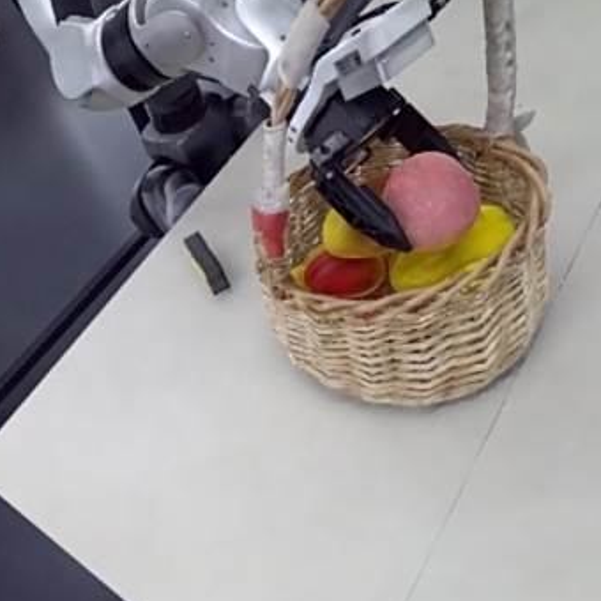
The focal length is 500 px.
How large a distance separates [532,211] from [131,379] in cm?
34.9

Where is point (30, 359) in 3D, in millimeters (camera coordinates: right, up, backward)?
(-869, -192, -1487)

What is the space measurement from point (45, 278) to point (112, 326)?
63.02 inches

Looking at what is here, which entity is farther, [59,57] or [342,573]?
[59,57]

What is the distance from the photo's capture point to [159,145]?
0.825 metres

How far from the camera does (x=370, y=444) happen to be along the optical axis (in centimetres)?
37.4

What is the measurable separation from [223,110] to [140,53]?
48.0 cm

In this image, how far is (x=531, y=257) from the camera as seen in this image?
1.129ft

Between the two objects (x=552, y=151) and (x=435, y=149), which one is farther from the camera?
(x=552, y=151)

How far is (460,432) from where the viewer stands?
1.211ft

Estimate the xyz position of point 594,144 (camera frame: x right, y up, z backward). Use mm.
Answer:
(263, 134, -538)

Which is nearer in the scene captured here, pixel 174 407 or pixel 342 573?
pixel 342 573

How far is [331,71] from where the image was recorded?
323mm

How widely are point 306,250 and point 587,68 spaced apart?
1.206 feet

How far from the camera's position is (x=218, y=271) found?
1.613 feet

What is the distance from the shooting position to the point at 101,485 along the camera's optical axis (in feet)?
1.281

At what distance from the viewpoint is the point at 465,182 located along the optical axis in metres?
0.352
